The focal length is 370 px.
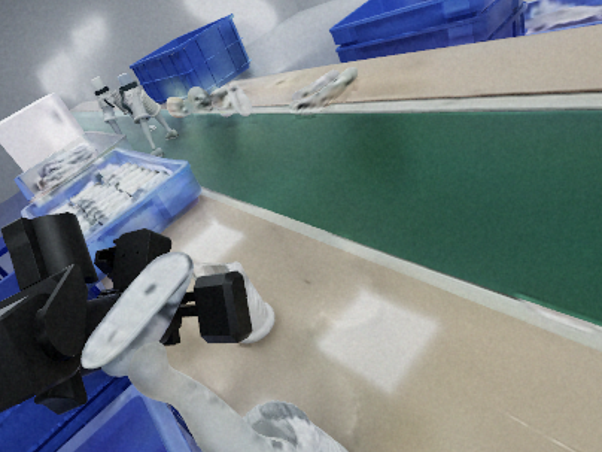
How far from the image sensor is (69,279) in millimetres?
233

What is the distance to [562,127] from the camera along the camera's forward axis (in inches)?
25.83

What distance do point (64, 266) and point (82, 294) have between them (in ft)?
0.132

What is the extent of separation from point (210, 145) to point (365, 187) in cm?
68.0

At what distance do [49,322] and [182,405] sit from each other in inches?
3.61

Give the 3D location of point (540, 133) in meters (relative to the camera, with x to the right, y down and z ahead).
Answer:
(0.361, -0.146, 0.663)

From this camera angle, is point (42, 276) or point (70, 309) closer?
point (70, 309)

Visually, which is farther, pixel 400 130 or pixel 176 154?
pixel 176 154

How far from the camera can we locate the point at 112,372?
17.8 centimetres

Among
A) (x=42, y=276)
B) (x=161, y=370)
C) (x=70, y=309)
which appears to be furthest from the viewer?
(x=42, y=276)

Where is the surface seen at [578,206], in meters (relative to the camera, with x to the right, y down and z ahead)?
(0.326, -0.025, 0.525)

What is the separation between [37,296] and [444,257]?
466 mm

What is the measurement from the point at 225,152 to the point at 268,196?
372 millimetres

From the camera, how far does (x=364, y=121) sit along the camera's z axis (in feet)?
3.036

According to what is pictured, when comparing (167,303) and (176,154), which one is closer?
(167,303)

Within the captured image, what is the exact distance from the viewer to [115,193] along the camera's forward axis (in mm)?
955

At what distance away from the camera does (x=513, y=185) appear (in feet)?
1.935

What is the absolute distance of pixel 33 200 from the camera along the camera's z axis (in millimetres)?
1109

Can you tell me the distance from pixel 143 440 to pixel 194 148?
0.983 m

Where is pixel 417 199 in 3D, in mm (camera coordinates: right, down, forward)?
(176, -44, 635)

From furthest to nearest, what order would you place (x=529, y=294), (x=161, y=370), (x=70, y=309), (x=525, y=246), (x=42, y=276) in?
(x=525, y=246), (x=529, y=294), (x=42, y=276), (x=70, y=309), (x=161, y=370)

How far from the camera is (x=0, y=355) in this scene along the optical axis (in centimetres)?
16.8

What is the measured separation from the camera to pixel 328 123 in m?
0.996
